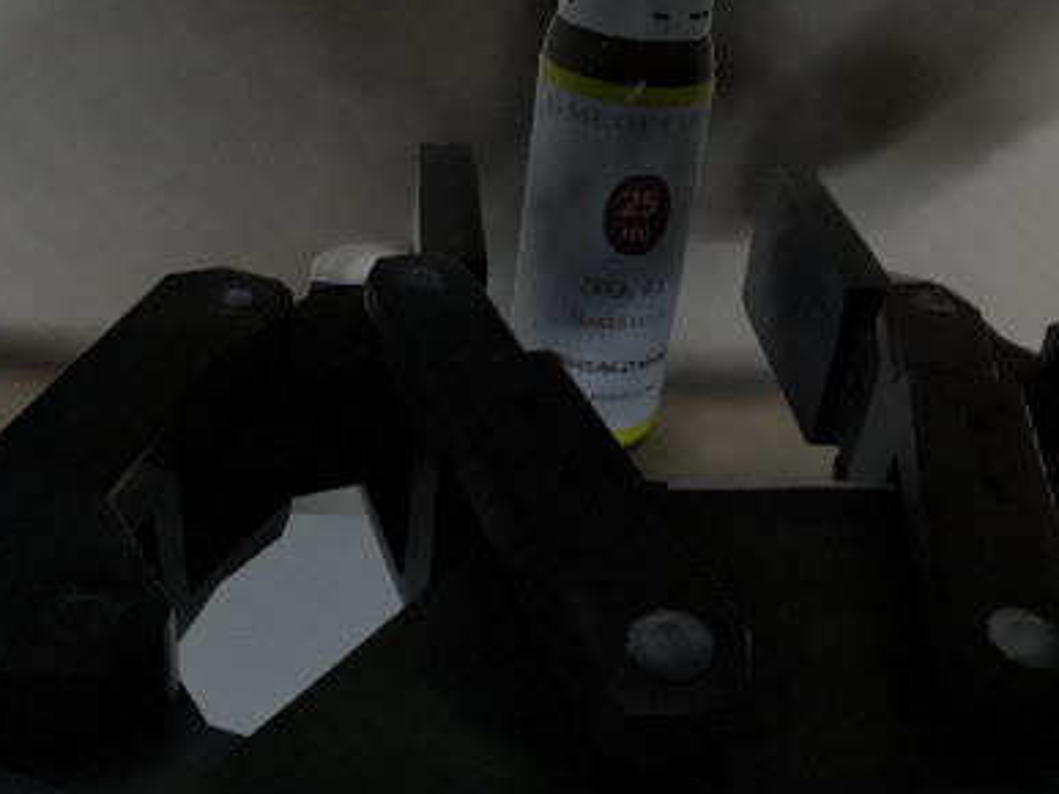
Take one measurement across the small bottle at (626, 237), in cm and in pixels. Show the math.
Real size ~ 2.3 cm
Opposite edges: (523, 222), (686, 246)
Apparent size = sqrt((686 - 523)**2 + (246 - 222)**2) = 165 px
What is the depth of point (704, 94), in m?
0.157
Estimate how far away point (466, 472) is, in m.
0.095
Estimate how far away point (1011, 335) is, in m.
0.195
